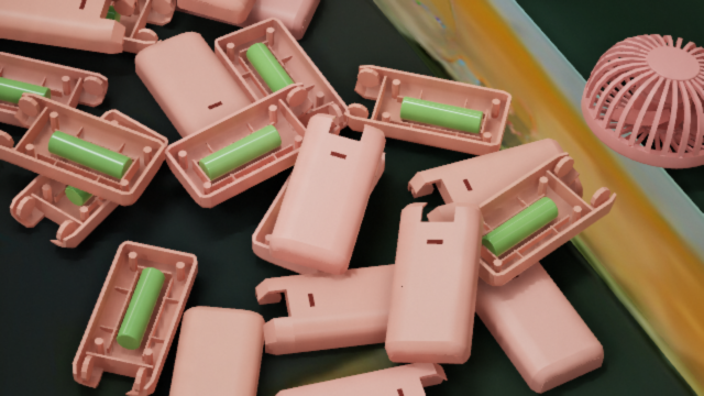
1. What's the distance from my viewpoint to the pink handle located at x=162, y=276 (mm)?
1172 mm.
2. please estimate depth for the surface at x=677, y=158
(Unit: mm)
1225 mm.
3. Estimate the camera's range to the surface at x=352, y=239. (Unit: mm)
1171 mm.
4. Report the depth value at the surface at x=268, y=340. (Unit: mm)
1149 mm.
